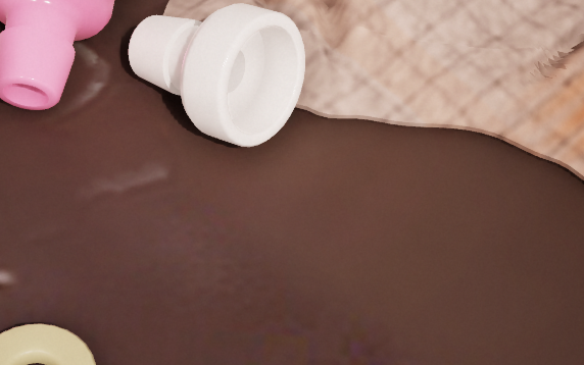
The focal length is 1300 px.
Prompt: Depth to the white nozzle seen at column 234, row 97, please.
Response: Roughly 23.7 cm.

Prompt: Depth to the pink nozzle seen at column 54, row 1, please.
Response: Roughly 23.5 cm.

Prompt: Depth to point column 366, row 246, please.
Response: Roughly 22.6 cm.

